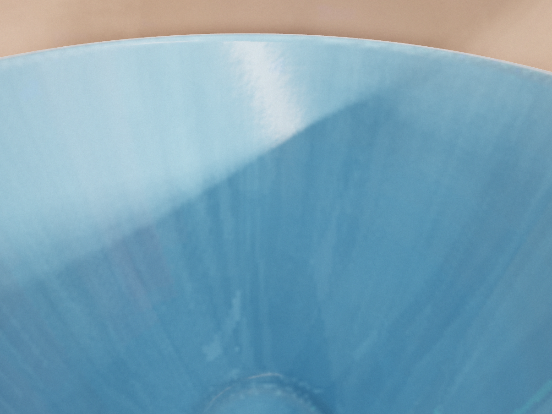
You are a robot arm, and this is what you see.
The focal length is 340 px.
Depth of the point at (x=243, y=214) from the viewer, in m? About 0.085 m from the camera.
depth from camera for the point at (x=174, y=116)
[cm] Roughly 6.7 cm.
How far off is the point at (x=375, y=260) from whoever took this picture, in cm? Estimated at 7.8 cm.
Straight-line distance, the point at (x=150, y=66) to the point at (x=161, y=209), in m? I'd say 0.030 m.
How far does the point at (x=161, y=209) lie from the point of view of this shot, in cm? About 7.5 cm.
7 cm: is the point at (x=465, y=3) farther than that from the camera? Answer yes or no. Yes.
